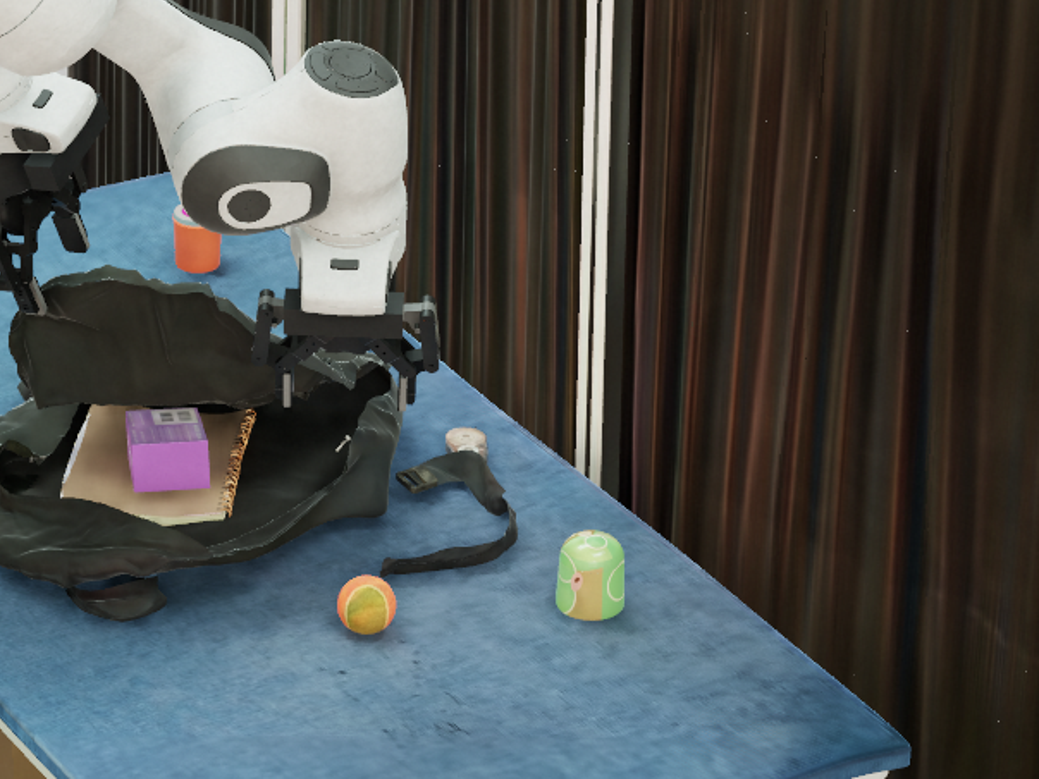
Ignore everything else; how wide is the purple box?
I'd estimate 7 centimetres.
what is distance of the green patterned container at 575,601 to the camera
409 centimetres or so.
